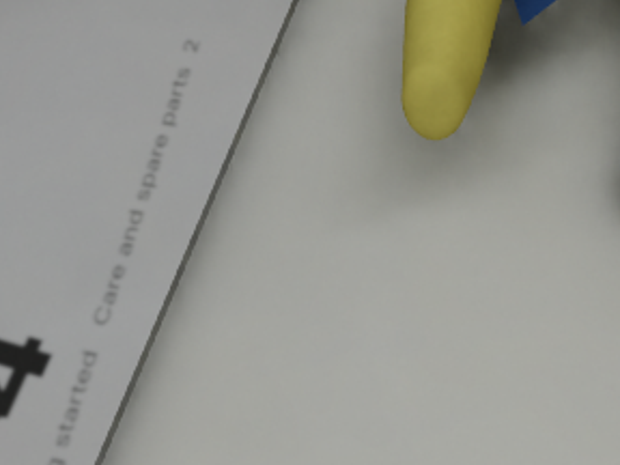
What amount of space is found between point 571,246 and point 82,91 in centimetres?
8.3

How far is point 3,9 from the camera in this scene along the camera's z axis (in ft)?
0.92

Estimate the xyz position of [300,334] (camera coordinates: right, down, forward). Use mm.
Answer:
(-1, 15, 250)

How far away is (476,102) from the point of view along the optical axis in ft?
0.87

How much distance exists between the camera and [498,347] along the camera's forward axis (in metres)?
0.25

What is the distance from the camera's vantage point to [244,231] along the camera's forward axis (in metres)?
0.26

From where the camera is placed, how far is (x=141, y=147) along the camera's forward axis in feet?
0.87

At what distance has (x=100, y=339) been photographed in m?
0.25

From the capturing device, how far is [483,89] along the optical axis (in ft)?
0.88

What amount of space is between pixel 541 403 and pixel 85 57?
0.310 ft

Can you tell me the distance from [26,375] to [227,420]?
0.100 ft

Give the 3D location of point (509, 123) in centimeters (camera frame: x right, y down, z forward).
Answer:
(3.2, -1.7, 26.4)

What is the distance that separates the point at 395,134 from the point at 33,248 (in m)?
0.06

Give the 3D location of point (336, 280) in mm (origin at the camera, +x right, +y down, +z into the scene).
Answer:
(4, 7, 254)

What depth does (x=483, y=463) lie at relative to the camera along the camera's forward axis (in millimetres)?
238

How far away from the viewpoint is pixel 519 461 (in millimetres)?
238
